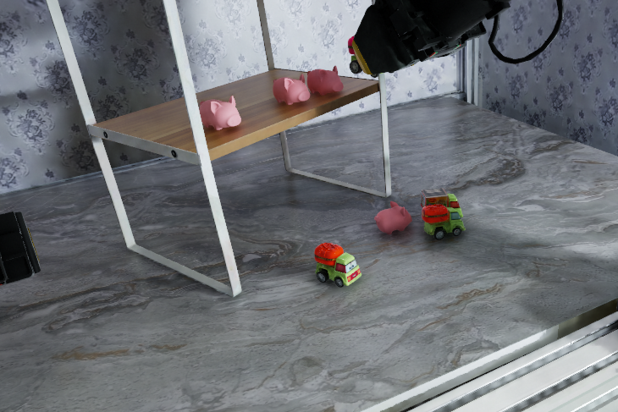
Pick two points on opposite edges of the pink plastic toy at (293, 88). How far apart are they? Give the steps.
Real size: about 4.2 cm
Edge pixels: (273, 94), (306, 85)
Apparent size = sqrt((306 - 273)^2 + (94 - 85)^2) = 34 px
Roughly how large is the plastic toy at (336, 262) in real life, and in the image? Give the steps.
Real size: about 4.5 cm
Edge pixels: (336, 244), (338, 286)
Apparent size = sqrt((338 - 336)^2 + (286 - 244)^2) = 42 px
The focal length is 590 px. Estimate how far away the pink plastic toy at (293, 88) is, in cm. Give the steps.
Depth = focal length * real size / apparent size = 590 * 4.2 / 34 = 72.9 cm
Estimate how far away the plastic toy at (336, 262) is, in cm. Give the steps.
Depth = focal length * real size / apparent size = 590 * 4.5 / 42 = 63.2 cm
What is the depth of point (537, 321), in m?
0.556
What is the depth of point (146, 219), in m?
0.812
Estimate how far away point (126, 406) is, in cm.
49.2
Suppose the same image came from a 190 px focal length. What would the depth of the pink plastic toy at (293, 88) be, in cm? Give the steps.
Depth = focal length * real size / apparent size = 190 * 4.2 / 34 = 23.5 cm
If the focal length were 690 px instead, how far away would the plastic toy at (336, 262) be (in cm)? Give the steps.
Depth = focal length * real size / apparent size = 690 * 4.5 / 42 = 73.9 cm
